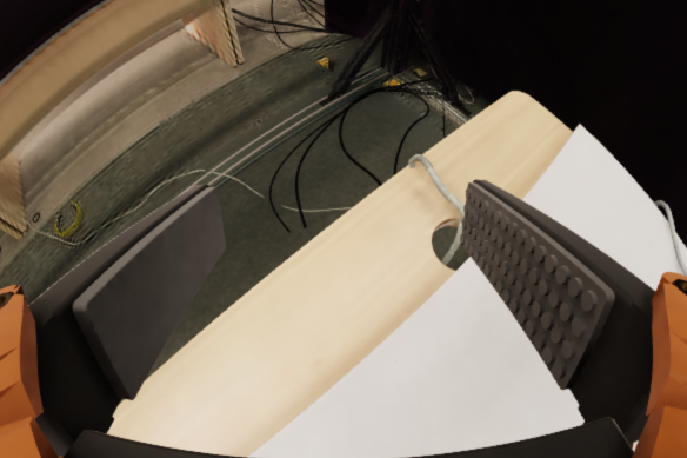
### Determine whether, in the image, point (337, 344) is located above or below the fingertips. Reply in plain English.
In the image, point (337, 344) is below the fingertips.

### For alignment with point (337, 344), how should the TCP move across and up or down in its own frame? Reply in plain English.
It's 0.3 centimeters left and 13.2 centimeters down in the gripper's frame.

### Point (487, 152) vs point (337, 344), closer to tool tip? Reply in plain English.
It would be point (337, 344).

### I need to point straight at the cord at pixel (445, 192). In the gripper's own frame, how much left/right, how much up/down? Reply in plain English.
You'd move 8.3 centimeters right and 3.4 centimeters down.

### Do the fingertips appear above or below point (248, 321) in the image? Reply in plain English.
The fingertips appear above point (248, 321) in the image.

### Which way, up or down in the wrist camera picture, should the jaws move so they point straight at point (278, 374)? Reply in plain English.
Down, as the camera sees it.

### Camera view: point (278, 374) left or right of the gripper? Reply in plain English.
Left.

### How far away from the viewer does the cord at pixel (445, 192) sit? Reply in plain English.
Roughly 25.2 centimeters from the viewpoint.

